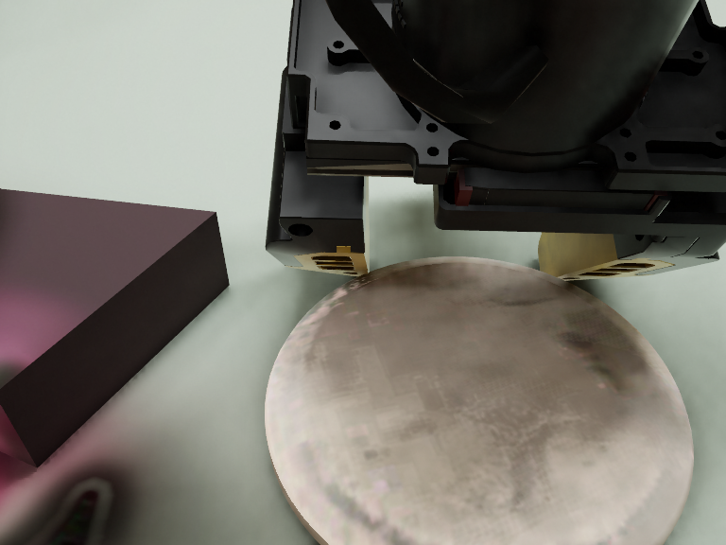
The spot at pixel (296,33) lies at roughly 149 mm from the camera.
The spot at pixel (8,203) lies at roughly 213 mm from the camera.
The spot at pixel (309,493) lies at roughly 160 mm from the camera.
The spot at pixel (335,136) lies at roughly 135 mm from the camera.
